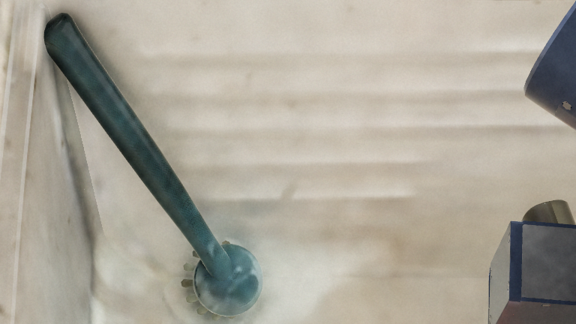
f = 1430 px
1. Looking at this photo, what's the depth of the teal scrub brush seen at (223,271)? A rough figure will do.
Depth: 41 in.
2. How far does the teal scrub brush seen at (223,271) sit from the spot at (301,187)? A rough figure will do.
They're about 3 in apart.
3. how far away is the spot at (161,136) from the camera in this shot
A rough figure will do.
Maybe 39 in.
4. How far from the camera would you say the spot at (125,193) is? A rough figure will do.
The depth is 41 in.
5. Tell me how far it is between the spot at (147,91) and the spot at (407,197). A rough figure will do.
approx 8 in
